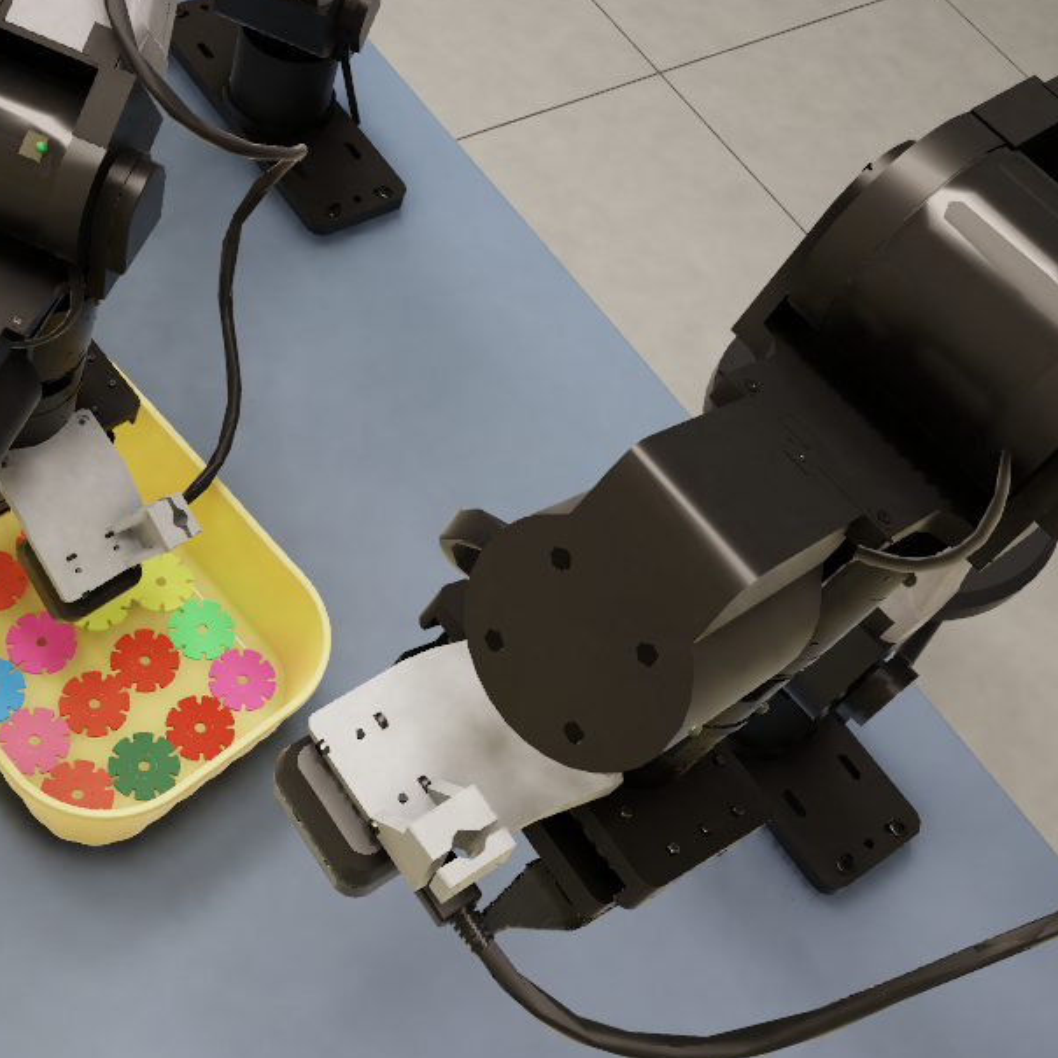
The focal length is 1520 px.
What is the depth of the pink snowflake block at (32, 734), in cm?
72.7
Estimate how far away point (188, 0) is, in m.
0.98
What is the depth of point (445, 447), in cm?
84.6
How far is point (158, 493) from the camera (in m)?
0.76
